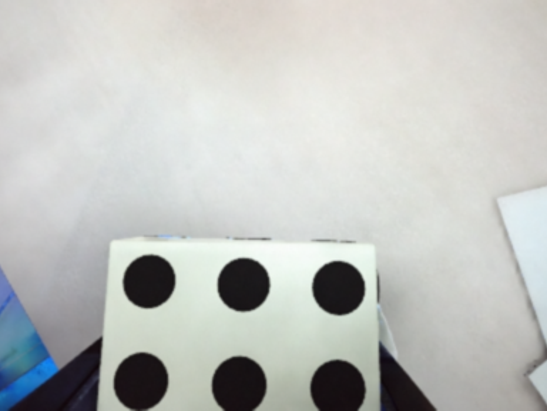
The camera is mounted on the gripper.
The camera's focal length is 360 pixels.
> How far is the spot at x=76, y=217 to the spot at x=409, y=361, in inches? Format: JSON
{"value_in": 5.9}
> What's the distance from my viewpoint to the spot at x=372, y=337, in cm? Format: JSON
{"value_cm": 7.2}
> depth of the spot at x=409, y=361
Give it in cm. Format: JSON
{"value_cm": 14.2}
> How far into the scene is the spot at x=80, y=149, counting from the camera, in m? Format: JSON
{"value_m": 0.155}
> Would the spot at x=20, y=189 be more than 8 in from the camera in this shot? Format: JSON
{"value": false}
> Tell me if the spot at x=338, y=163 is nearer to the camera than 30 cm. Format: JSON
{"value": true}
